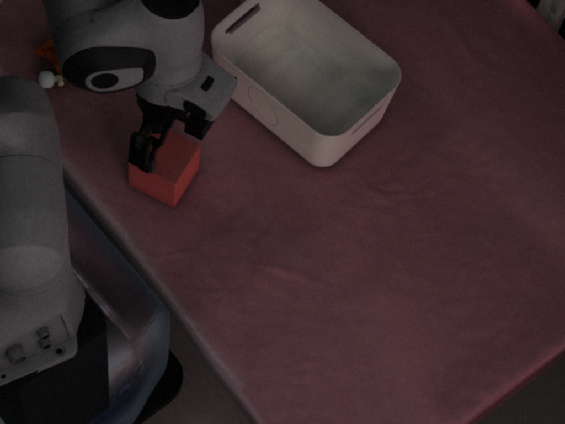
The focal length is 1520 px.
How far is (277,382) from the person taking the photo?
6.540 feet

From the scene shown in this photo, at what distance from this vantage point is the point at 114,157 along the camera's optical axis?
83.98 inches

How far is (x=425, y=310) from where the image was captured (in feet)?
6.763

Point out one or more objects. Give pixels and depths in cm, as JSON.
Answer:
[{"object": "white basket", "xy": [344, 99], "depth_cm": 221.0}]

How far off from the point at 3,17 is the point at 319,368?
2.320 ft

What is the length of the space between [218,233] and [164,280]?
10.5 cm

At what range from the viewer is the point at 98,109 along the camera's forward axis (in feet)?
7.112

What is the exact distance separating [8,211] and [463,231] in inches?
29.03

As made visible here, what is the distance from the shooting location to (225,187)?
2.125 meters

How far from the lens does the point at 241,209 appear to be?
6.925 ft

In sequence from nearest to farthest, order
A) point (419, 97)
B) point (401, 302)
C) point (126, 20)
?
point (126, 20) < point (401, 302) < point (419, 97)

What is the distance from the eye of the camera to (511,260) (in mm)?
2109

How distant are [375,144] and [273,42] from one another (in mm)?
223

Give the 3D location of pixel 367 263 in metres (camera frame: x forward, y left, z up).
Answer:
(2.088, -0.117, -0.071)

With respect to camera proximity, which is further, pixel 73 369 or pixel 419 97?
pixel 419 97

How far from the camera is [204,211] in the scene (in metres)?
2.104

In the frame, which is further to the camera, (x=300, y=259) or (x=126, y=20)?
(x=300, y=259)

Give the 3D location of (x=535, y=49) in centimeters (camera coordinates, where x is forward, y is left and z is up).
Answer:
(228.3, -38.1, 24.4)
